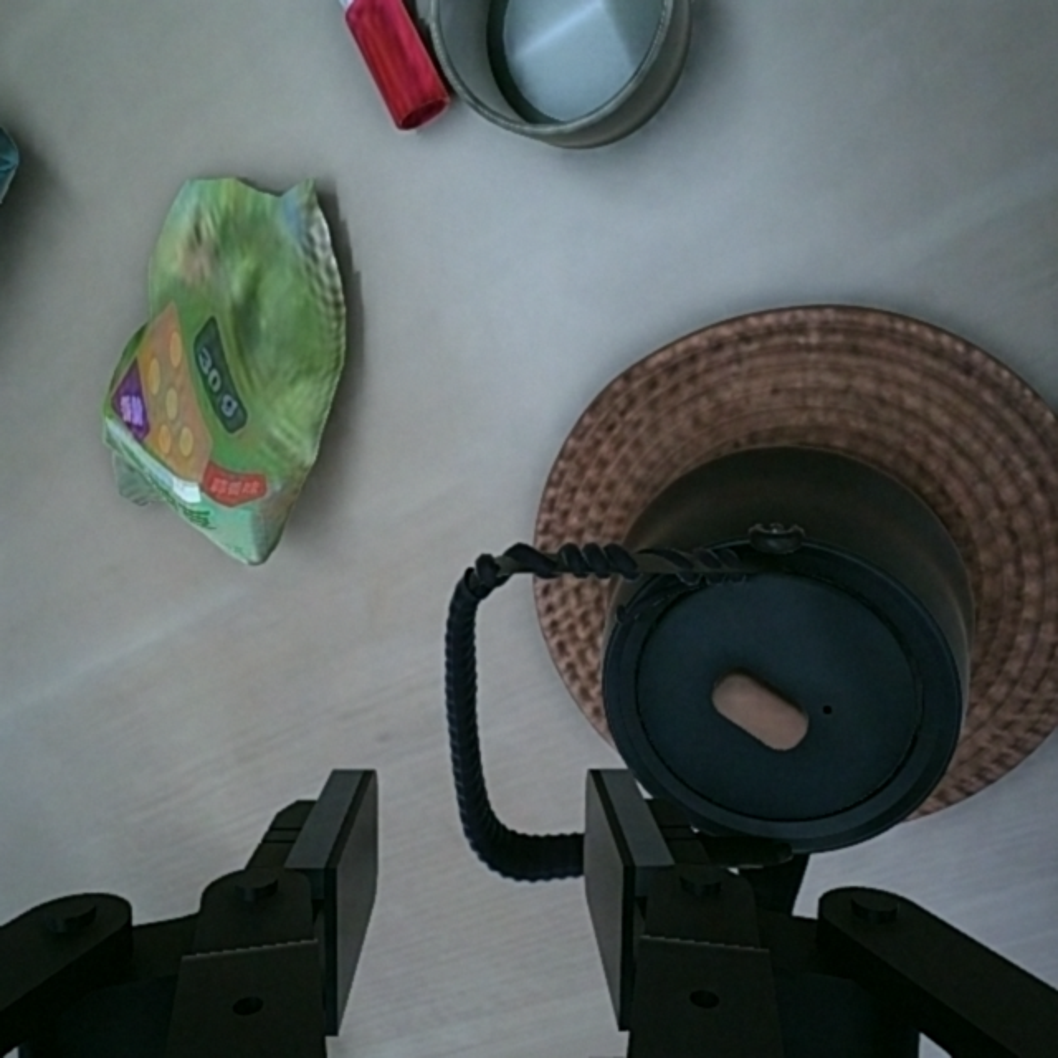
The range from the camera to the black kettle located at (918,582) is 8 in.
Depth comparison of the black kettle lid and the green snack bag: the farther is the green snack bag.
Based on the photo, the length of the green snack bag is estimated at 4 in.
